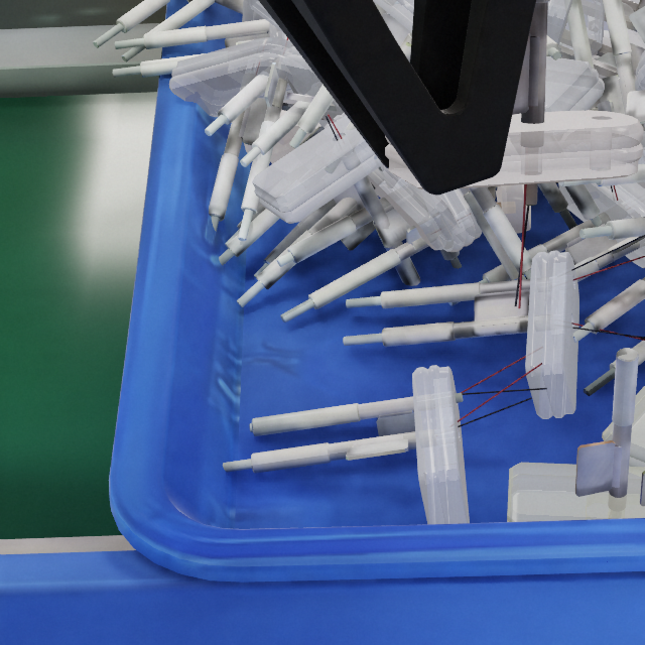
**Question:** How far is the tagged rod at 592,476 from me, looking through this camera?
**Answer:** approx. 476 mm

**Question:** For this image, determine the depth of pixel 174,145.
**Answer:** approx. 588 mm

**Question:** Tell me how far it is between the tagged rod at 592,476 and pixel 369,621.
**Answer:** approx. 69 mm

